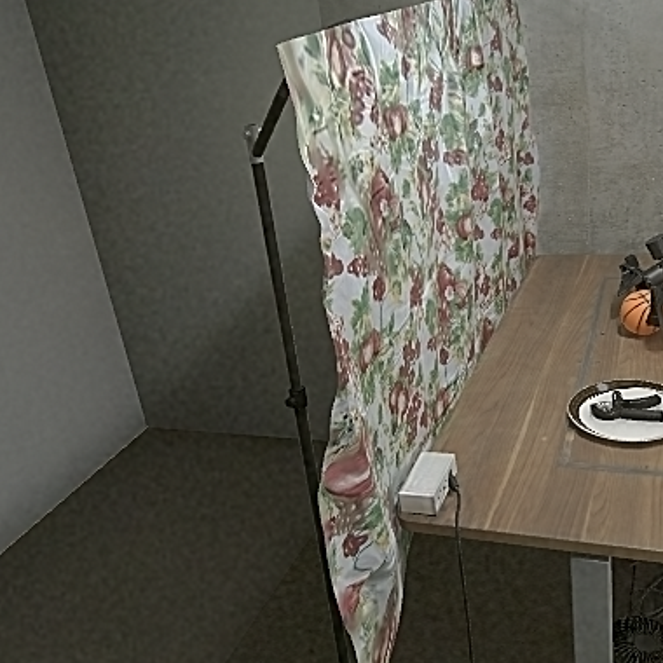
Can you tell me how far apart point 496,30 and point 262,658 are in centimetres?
191.8

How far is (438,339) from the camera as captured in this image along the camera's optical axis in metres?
1.670

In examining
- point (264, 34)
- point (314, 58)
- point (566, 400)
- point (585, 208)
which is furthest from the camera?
point (264, 34)

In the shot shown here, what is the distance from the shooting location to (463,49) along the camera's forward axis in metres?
1.772

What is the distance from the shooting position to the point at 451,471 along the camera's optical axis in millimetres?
1462

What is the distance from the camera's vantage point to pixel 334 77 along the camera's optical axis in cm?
114.5

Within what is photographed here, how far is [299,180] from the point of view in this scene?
114.47 inches

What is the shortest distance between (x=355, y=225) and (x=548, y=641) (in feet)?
5.066

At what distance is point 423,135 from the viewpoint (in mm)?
1516

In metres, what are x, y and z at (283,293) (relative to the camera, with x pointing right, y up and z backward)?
(-0.074, 0.061, -1.239)

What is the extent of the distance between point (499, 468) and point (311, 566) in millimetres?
1342

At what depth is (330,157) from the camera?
113.3 centimetres

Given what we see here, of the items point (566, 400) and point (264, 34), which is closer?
point (566, 400)

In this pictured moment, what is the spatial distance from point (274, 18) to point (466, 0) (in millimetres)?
1110

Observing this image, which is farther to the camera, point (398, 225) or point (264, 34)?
point (264, 34)

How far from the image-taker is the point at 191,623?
252.5cm

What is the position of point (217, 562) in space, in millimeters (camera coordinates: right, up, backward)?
(-391, -809, -2777)
